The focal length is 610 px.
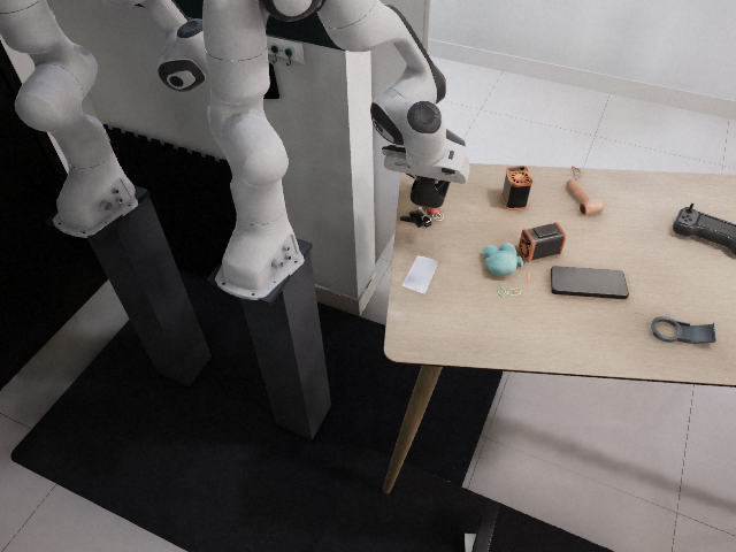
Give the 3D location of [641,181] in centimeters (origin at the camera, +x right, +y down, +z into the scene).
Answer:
(77.2, -26.8, 172.9)

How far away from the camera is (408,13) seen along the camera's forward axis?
2.00m

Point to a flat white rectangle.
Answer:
(426, 273)

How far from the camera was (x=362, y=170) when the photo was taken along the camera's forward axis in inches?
76.64

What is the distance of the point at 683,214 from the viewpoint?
1576 millimetres

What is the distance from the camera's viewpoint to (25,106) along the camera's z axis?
128.6 centimetres

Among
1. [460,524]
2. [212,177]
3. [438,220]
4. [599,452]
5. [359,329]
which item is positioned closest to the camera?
[438,220]

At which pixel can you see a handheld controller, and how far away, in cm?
(689,220), 156.1 cm

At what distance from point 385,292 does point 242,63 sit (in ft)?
4.90

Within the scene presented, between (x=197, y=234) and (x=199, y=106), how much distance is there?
0.58 m

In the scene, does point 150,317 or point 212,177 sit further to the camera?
point 212,177

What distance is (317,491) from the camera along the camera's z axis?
193.3cm

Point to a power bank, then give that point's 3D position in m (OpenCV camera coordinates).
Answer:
[589,282], at (0.531, 0.015, 1.468)

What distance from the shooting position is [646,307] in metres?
1.43

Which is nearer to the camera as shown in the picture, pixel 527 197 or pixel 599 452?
pixel 527 197

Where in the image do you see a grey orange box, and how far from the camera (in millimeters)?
(534, 238), 1490 millimeters

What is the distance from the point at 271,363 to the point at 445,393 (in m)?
0.69

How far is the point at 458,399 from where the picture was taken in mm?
2136

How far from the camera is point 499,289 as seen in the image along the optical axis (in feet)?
4.86

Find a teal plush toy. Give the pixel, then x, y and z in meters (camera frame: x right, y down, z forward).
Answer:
(506,265), at (0.335, -0.026, 1.477)

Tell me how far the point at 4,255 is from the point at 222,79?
1377mm

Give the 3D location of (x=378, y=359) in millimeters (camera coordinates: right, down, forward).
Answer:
(40, 307, 2253)
